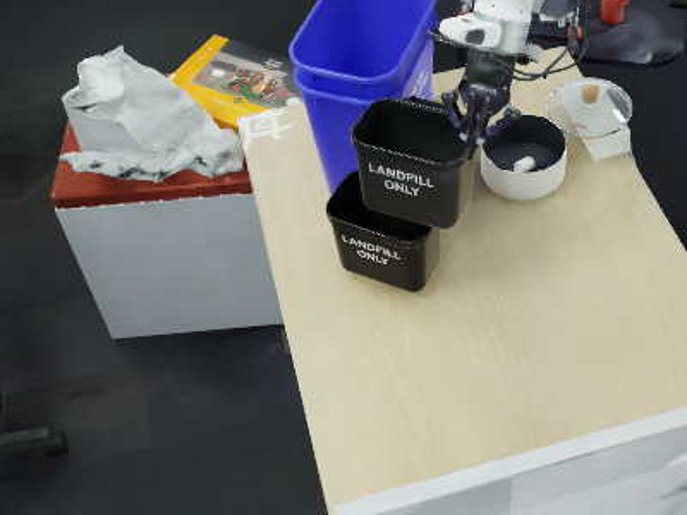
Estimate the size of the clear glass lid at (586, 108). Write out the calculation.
Actual span ≈ 16.8 cm
Opposite edges: (546, 108), (631, 108)
Span in pixels = 631 - 546 = 85 px
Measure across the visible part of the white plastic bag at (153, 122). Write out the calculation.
Actual span ≈ 23.4 cm
Opposite edges: (150, 180), (156, 70)
Span in pixels = sqrt((156 - 150)^2 + (180 - 70)^2) = 110 px
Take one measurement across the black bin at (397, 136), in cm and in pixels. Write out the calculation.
Actual span ≈ 20.4 cm
Opposite edges: (352, 142), (474, 175)
Span in pixels = sqrt((474 - 352)^2 + (175 - 142)^2) = 126 px
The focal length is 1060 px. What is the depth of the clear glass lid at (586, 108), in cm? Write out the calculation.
Distance = focal length * actual span / span in pixels = 1060 * 16.8 / 85 = 209.5 cm
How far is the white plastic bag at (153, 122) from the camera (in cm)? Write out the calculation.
Distance = focal length * actual span / span in pixels = 1060 * 23.4 / 110 = 225.5 cm
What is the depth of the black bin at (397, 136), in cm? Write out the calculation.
Distance = focal length * actual span / span in pixels = 1060 * 20.4 / 126 = 171.6 cm
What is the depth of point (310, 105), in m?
1.836
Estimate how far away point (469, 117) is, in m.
1.618
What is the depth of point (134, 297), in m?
2.608
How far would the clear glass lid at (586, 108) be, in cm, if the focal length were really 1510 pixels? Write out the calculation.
Distance = focal length * actual span / span in pixels = 1510 * 16.8 / 85 = 298.4 cm
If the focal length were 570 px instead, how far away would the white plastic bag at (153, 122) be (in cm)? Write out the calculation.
Distance = focal length * actual span / span in pixels = 570 * 23.4 / 110 = 121.3 cm
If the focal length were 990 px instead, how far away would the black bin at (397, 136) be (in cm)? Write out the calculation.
Distance = focal length * actual span / span in pixels = 990 * 20.4 / 126 = 160.3 cm
